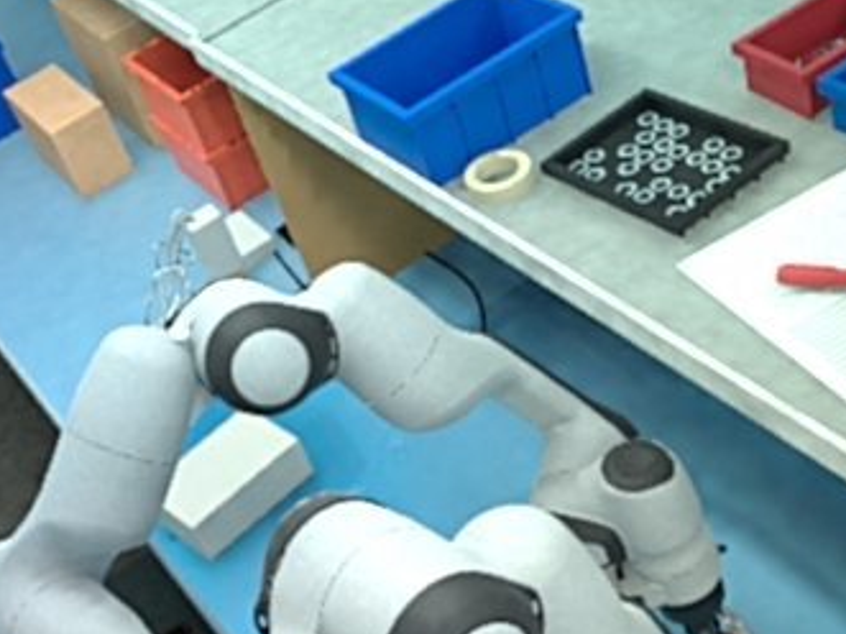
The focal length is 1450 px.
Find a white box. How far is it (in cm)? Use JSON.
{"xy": [241, 481], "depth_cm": 202.7}
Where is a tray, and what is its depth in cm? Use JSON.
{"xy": [752, 141], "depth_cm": 154.2}
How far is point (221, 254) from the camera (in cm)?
234.2
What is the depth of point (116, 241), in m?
2.72
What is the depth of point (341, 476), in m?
2.09
